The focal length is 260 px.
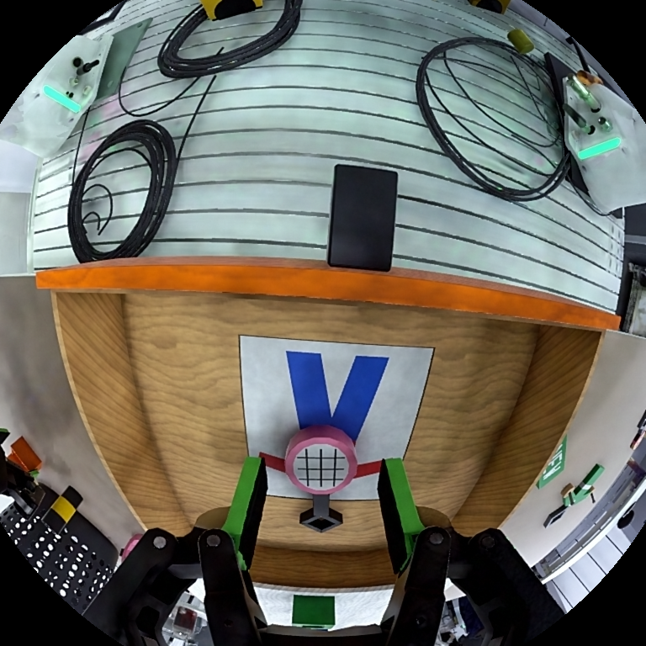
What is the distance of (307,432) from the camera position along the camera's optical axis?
0.109 meters

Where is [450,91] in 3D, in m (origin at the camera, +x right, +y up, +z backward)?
(0.145, 0.263, -0.188)

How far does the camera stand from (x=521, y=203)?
0.221 m

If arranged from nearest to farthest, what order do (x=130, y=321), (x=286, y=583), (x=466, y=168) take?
1. (x=130, y=321)
2. (x=286, y=583)
3. (x=466, y=168)

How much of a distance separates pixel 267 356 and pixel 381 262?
0.207 feet

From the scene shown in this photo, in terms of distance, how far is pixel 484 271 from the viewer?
0.798 feet

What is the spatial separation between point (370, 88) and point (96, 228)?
358mm

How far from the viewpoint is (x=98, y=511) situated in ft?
0.588

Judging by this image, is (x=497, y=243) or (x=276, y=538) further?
(x=497, y=243)

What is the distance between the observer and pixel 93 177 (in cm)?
20.8

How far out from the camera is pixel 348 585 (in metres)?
0.120

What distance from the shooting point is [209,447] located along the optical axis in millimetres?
118

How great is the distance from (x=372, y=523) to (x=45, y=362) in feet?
0.889

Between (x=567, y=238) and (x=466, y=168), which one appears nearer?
(x=466, y=168)

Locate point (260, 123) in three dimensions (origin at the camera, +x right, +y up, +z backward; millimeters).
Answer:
(-63, 200, -203)

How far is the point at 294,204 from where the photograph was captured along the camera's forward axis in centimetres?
22.7

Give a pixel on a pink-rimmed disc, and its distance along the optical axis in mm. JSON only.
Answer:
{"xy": [320, 447], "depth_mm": 106}

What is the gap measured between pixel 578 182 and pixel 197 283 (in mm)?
432
